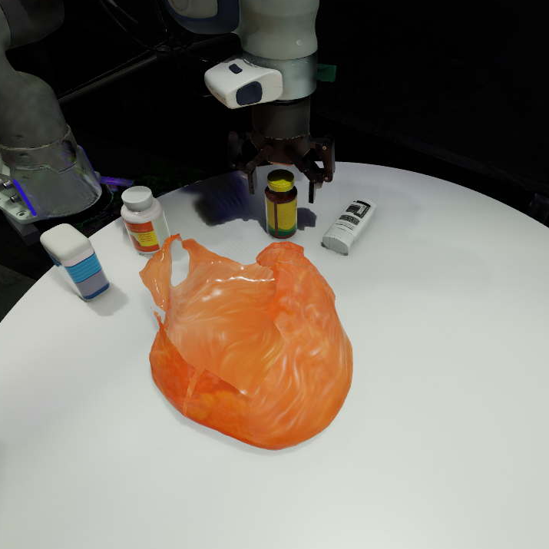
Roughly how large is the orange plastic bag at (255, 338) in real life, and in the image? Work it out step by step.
Real size ≈ 21.3 cm
Edge pixels: (150, 351), (343, 328)
Size in pixels = √((343 − 150)² + (351 − 328)²) = 194 px
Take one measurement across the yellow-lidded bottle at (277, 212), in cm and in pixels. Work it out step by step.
Real size ≈ 4.9 cm
Edge pixels: (265, 212), (297, 212)
Size in pixels = 297 − 265 = 32 px
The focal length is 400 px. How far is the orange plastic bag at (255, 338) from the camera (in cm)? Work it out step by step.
Depth = focal length × real size ÷ size in pixels = 400 × 21.3 ÷ 194 = 43.9 cm
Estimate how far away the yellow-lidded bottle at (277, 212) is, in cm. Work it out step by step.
Depth = focal length × real size ÷ size in pixels = 400 × 4.9 ÷ 32 = 61.3 cm
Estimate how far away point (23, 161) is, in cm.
69.7
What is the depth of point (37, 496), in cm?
38.5
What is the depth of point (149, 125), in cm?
228.5
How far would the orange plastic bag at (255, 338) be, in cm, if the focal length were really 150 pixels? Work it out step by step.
Depth = focal length × real size ÷ size in pixels = 150 × 21.3 ÷ 194 = 16.5 cm
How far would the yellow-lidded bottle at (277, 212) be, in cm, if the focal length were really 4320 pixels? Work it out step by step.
Depth = focal length × real size ÷ size in pixels = 4320 × 4.9 ÷ 32 = 661.5 cm
